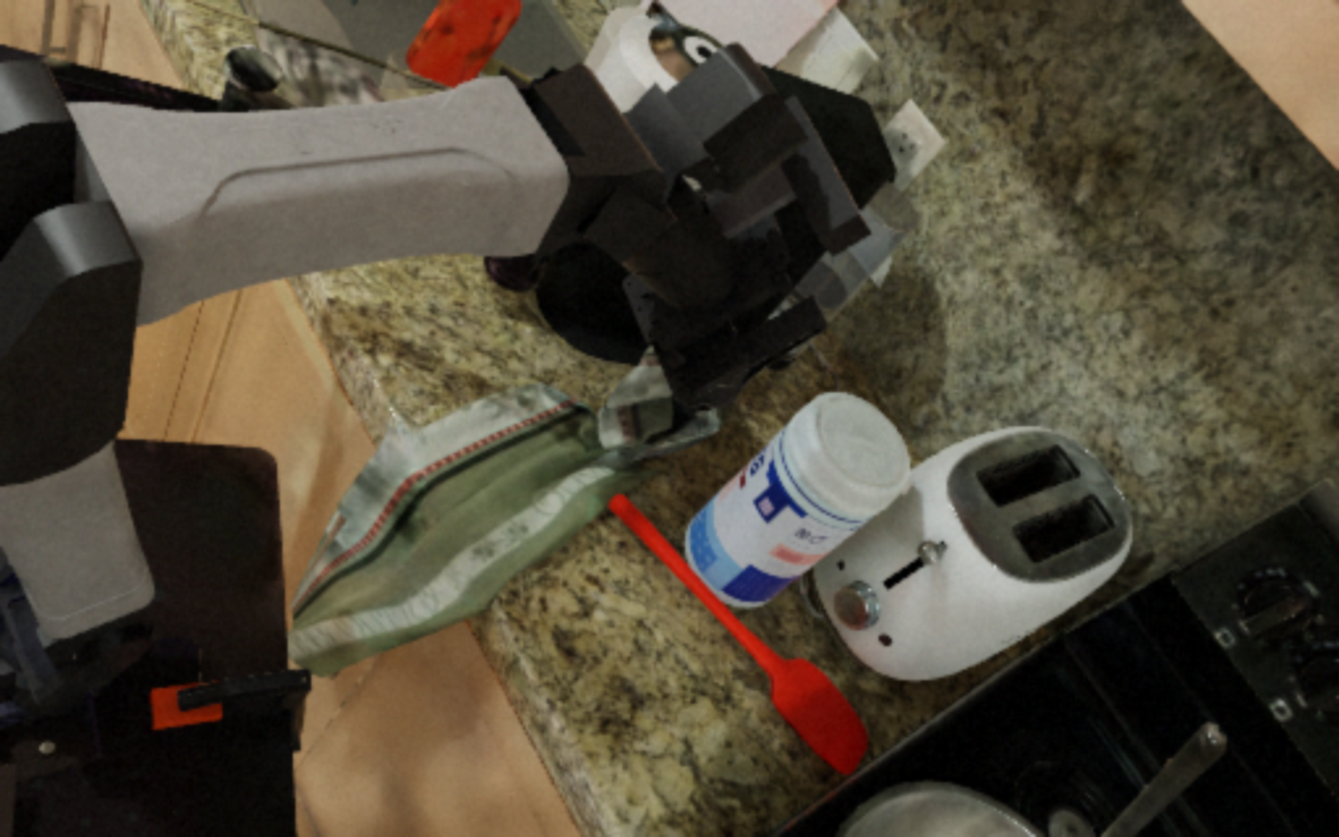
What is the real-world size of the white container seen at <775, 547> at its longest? ~22.8 centimetres
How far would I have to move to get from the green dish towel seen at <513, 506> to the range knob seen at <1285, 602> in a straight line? ~65.5 centimetres
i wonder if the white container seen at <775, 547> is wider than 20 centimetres No
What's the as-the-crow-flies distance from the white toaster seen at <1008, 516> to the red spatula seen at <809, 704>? ~24.4 centimetres
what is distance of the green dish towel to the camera ~93.5 centimetres
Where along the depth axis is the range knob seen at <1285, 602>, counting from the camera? ~90.6 centimetres
